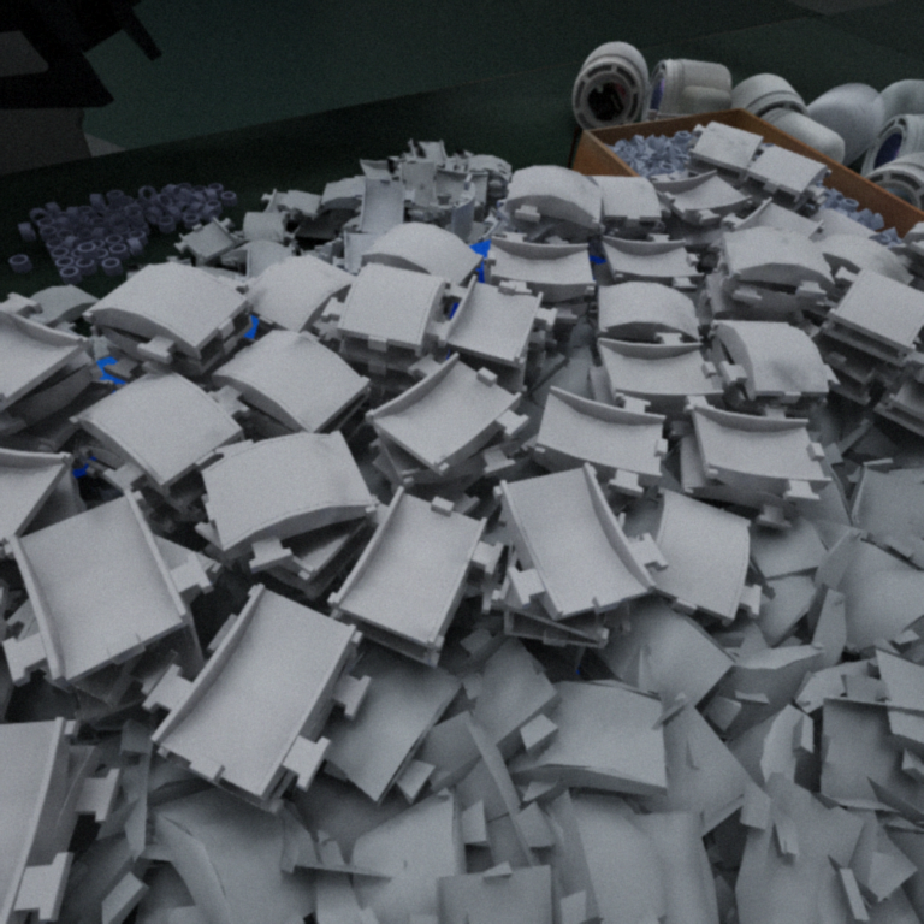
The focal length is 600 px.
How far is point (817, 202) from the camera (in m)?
0.228
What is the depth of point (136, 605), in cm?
10.8
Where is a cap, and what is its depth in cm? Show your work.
Pixel: (302, 403)
Endpoints: (234, 357), (353, 400)
Size in pixels = sqrt((353 - 234)^2 + (400 - 357)^2) = 127 px
True size: about 3.1 cm
Depth = focal length * true size / size in pixels = 600 * 3.1 / 127 = 14.6 cm
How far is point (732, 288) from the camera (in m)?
0.185
